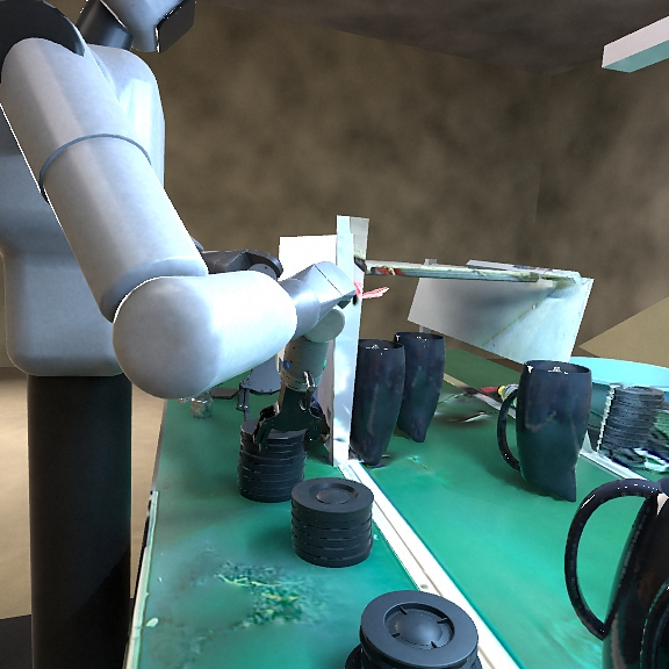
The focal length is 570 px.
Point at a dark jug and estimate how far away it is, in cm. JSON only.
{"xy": [556, 424], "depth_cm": 95.8}
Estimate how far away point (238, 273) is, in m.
0.48
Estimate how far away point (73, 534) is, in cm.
73.8
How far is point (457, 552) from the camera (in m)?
0.80
